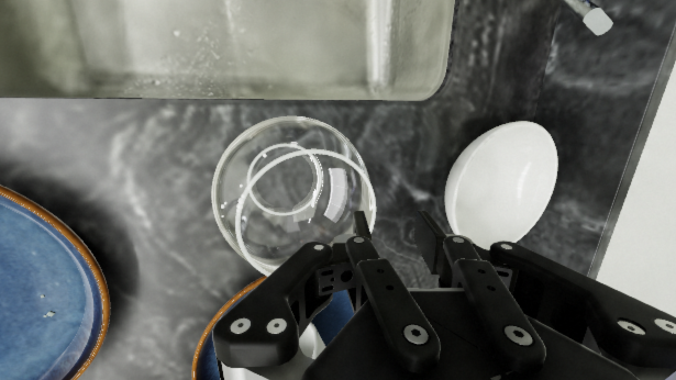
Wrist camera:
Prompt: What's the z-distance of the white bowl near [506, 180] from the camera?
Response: The distance from the camera to the white bowl near [506, 180] is 331 millimeters.

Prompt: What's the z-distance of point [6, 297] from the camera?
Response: The distance from the camera to point [6, 297] is 195 millimeters.

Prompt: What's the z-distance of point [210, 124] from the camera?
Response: The distance from the camera to point [210, 124] is 214 millimeters.

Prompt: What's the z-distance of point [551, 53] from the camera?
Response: The distance from the camera to point [551, 53] is 311 millimeters.

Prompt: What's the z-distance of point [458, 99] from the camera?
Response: The distance from the camera to point [458, 99] is 290 millimeters.

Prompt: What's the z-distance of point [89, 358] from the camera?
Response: The distance from the camera to point [89, 358] is 209 millimeters.

